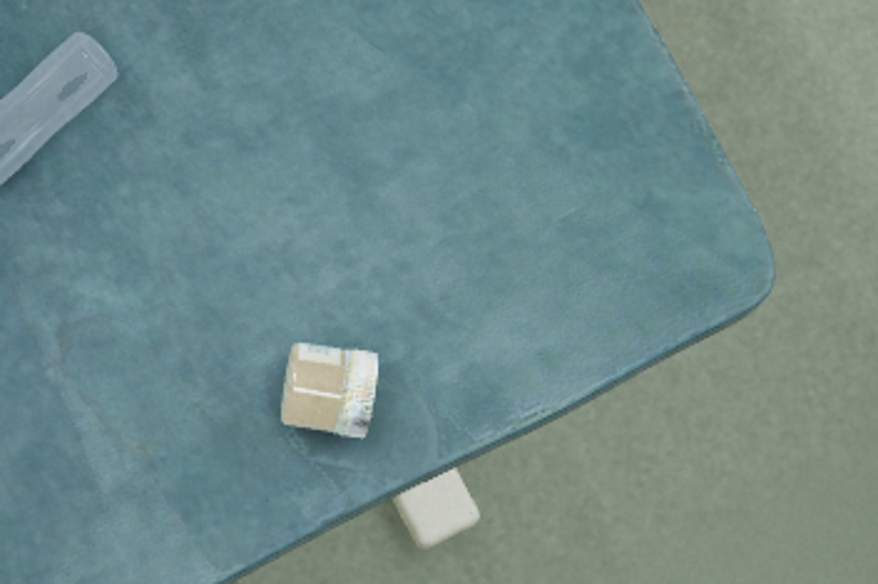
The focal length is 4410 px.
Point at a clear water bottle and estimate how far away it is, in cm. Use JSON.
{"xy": [53, 98], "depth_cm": 370.2}
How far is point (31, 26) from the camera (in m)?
3.773
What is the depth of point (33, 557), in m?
3.631
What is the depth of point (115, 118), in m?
3.755
